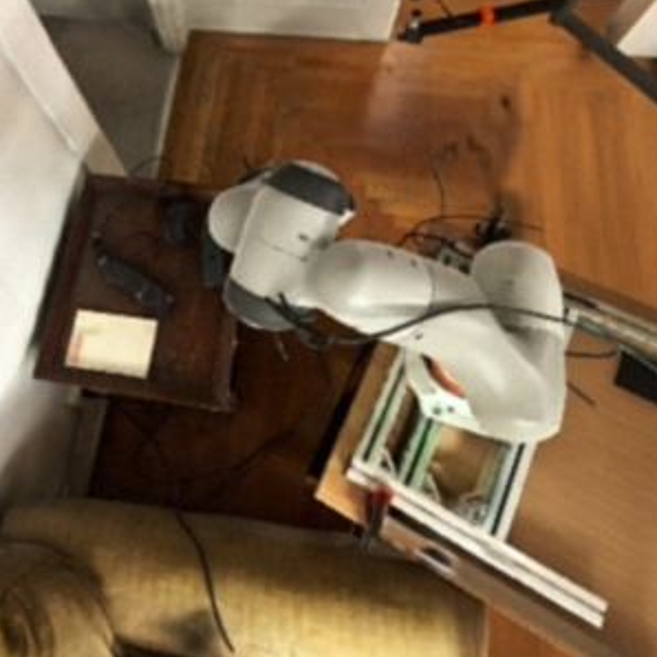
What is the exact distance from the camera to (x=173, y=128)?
198.0 cm

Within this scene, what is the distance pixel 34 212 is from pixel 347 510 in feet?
2.810

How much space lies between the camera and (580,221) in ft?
6.754

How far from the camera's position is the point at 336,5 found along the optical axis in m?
1.933

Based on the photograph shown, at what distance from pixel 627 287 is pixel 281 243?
168.9 centimetres

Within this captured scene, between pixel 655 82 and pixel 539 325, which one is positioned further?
pixel 655 82

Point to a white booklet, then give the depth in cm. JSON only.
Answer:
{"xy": [91, 329], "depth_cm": 116.2}

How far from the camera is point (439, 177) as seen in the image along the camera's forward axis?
2043 millimetres

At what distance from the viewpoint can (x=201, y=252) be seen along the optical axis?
1.231 m

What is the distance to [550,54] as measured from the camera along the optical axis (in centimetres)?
217.9

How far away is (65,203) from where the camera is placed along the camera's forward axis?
1194mm

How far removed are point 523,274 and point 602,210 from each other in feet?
4.908

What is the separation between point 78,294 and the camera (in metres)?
1.181

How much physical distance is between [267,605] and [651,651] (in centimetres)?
59.1

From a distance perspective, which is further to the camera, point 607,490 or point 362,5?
point 362,5

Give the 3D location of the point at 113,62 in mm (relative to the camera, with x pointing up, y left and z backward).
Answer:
(1142, 917, -2005)

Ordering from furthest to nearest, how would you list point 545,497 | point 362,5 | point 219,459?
1. point 362,5
2. point 219,459
3. point 545,497

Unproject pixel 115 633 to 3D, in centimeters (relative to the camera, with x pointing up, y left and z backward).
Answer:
(-52.6, 40.0, -105.6)
